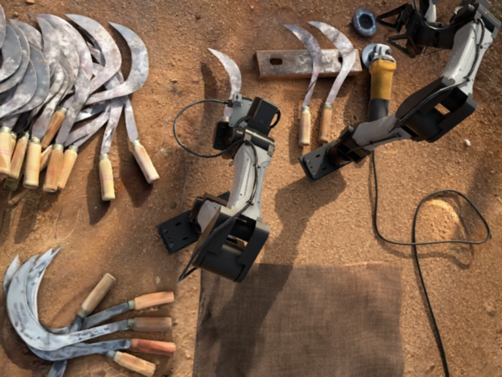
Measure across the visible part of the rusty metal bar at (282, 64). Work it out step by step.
Physical size ~ 8.2 cm
Edge pixels: (282, 50), (283, 79)
Apparent size = sqrt((283 - 282)**2 + (79 - 50)**2) = 29 px
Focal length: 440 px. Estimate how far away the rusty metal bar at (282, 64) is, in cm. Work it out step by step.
Depth = focal length * physical size / apparent size = 440 * 8.2 / 29 = 124.4 cm
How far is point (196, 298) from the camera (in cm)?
112.1
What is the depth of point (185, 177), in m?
1.168
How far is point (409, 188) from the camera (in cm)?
138.3
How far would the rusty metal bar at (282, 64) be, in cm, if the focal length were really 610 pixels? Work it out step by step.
Depth = focal length * physical size / apparent size = 610 * 8.2 / 29 = 172.5 cm
